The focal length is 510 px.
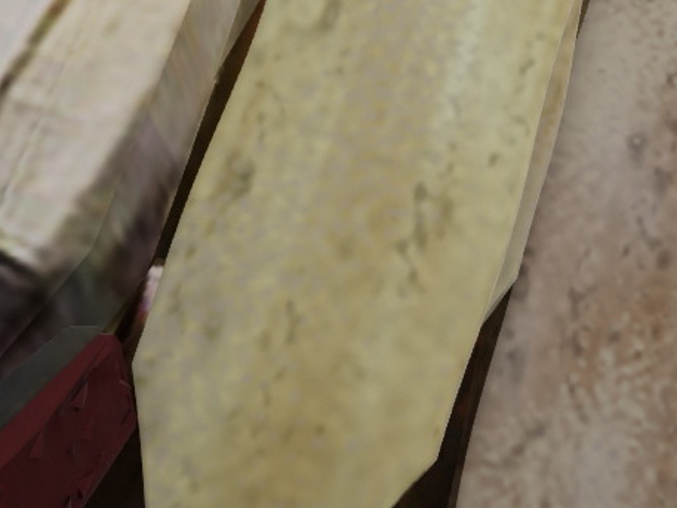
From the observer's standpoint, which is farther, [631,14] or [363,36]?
[631,14]

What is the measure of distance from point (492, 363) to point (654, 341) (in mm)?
50

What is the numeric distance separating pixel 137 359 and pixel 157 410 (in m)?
0.014

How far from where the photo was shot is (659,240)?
154mm

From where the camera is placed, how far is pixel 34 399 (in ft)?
0.198

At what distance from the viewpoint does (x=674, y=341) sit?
5.72 inches

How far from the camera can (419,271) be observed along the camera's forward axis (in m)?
0.124

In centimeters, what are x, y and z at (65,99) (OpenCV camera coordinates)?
(-7.7, -4.3, 15.7)

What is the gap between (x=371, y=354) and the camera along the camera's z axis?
12.0cm

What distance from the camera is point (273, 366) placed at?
0.122 metres

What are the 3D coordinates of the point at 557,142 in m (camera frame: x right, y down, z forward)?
(0.072, -0.036, 0.164)

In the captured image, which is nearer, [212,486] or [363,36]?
[212,486]

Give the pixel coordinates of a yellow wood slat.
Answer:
[261, 304]

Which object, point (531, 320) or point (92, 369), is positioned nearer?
point (92, 369)

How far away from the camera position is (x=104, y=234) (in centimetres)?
13.6

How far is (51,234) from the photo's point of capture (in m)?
0.138

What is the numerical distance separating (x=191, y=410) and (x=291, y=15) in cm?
10.8

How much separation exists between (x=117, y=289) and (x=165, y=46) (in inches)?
2.76
